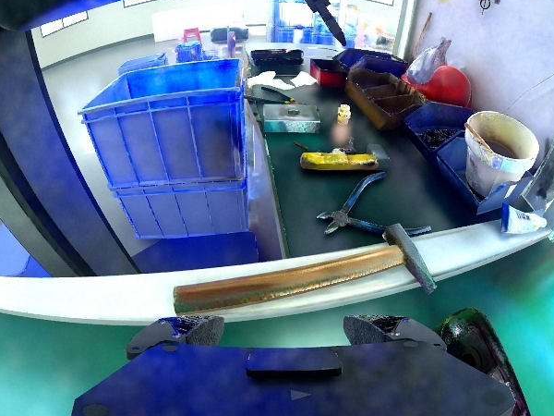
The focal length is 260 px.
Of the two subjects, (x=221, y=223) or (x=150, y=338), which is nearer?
(x=150, y=338)

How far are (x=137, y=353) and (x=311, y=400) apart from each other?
0.075 m

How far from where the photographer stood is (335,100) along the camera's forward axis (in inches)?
23.54

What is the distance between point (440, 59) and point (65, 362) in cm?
82.0

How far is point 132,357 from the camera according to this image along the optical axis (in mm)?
78

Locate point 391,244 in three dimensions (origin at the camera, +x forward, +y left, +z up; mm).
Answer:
(269, -127, -40)

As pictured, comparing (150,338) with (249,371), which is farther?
(150,338)

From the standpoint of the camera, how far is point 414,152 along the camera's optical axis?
1.478 feet

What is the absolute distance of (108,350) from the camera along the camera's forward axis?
19.4cm

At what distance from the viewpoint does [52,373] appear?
160 mm

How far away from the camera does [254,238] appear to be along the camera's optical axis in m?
0.872

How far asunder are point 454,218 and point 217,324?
14.11 inches

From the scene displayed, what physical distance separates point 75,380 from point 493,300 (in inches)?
18.97

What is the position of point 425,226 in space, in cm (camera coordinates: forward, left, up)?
(30.7, -19.6, -2.5)

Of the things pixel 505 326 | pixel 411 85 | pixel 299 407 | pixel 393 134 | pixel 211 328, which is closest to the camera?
pixel 299 407

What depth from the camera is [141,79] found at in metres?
1.019

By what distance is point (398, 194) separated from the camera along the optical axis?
0.362m

